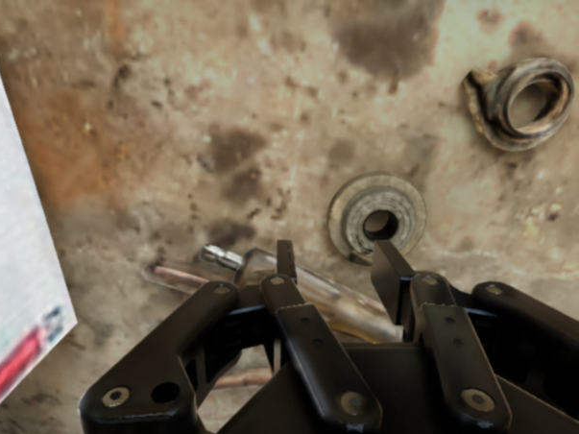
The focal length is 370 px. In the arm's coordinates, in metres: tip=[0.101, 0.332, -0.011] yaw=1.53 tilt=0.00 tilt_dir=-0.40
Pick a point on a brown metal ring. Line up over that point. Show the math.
Brown metal ring: pixel (500, 87)
Going straight down, the gripper lands at: (318, 218)
Error right in the picture ≈ 0.090 m
Error up in the picture ≈ 0.075 m
Picture right, in the arm's axes = (cos(yaw), sin(yaw)) = (cos(1.53), sin(1.53)) = (0.041, 0.999)
Picture up, in the arm's axes = (-sin(yaw), cos(yaw)) = (-0.999, 0.041)
Move = error right × picture right + error up × picture up = 0.090 × (0.041, 0.999) + 0.075 × (-0.999, 0.041) = (-0.071, 0.093) m
New position = tip + move = (0.101, 0.332) + (-0.071, 0.093) = (0.030, 0.425) m
Length of the move = √((-0.071)² + 0.093²) = 0.117 m
Lined up to begin with (within 0.02 m)? 0.117 ≥ 0.02, so no
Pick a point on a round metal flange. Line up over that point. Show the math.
Round metal flange: pixel (378, 185)
Going straight down, the gripper lands at: (318, 218)
Error right in the picture ≈ 0.032 m
Error up in the picture ≈ 0.023 m
Picture right, in the arm's axes = (cos(yaw), sin(yaw)) = (cos(1.53), sin(1.53)) = (0.041, 0.999)
Picture up, in the arm's axes = (-sin(yaw), cos(yaw)) = (-0.999, 0.041)
Move = error right × picture right + error up × picture up = 0.032 × (0.041, 0.999) + 0.023 × (-0.999, 0.041) = (-0.022, 0.033) m
New position = tip + move = (0.101, 0.332) + (-0.022, 0.033) = (0.079, 0.365) m
Length of the move = √((-0.022)² + 0.033²) = 0.040 m
Lined up to begin with (within 0.02 m)? 0.040 ≥ 0.02, so no
